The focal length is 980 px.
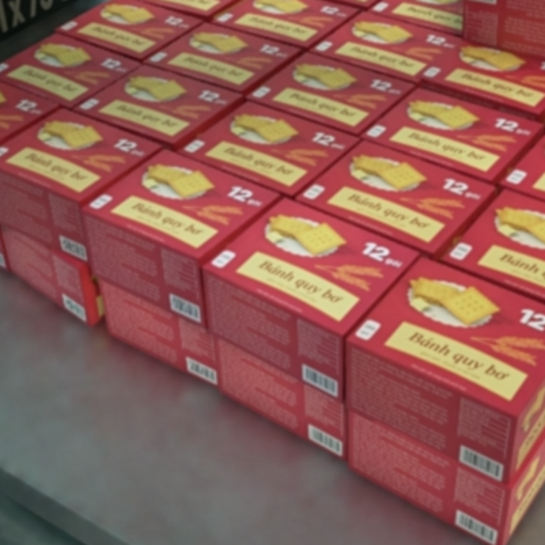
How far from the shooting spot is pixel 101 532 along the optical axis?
24.69 inches

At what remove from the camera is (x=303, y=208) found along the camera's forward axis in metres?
0.674

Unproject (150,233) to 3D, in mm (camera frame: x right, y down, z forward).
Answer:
(-83, -27, 658)

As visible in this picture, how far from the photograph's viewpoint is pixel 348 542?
0.612 meters

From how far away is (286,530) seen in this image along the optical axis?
62.0 cm

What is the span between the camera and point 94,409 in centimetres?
70.1

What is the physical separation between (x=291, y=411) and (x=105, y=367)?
6.09 inches

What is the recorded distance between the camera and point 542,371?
552 millimetres

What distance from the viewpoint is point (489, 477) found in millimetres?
570

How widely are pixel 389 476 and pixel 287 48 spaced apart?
0.404 m

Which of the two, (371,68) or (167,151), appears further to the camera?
(371,68)

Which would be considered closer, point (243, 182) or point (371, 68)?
point (243, 182)

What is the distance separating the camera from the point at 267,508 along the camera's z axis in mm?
633

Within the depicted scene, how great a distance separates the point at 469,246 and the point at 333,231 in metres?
0.089

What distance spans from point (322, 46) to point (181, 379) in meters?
0.329

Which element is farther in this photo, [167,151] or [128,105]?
[128,105]

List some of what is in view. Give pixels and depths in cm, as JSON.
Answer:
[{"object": "biscuit box", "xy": [537, 4], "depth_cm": 79.0}]

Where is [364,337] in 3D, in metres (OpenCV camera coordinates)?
(0.054, 0.038, 0.580)
